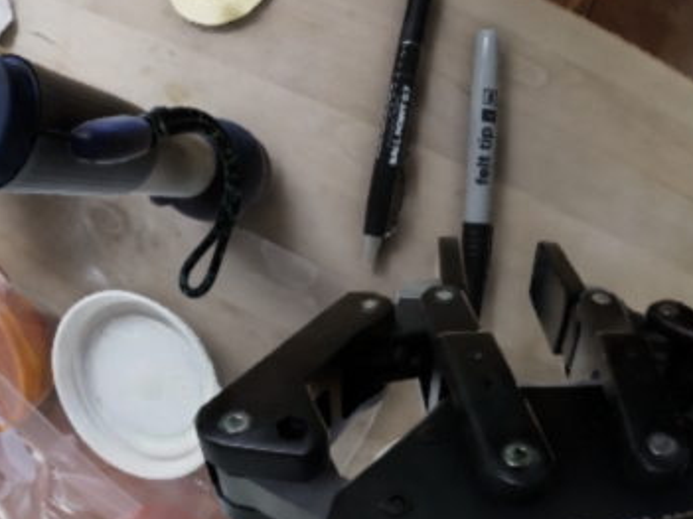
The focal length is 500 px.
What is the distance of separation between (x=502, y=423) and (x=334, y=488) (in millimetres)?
30

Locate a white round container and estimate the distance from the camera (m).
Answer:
(147, 379), 0.234 m

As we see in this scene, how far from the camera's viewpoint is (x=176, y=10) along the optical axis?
0.215 meters

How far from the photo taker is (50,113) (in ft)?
0.263

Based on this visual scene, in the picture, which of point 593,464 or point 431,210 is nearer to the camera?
point 593,464

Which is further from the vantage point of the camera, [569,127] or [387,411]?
[387,411]

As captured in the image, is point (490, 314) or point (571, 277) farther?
point (490, 314)

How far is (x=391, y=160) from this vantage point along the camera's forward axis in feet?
0.670

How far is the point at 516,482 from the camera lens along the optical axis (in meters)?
0.067

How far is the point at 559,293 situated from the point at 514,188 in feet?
0.289

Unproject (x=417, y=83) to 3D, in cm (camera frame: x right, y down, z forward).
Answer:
(3.1, -7.8, 21.0)

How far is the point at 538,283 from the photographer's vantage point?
157 millimetres

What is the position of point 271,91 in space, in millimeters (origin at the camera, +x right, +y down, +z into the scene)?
(-35, -76, 218)

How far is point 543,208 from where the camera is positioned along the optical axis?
0.210 metres

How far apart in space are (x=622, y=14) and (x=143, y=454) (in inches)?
51.14

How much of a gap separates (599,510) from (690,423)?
0.032 metres

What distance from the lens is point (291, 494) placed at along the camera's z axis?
0.079 meters

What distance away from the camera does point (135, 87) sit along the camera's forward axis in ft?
0.739
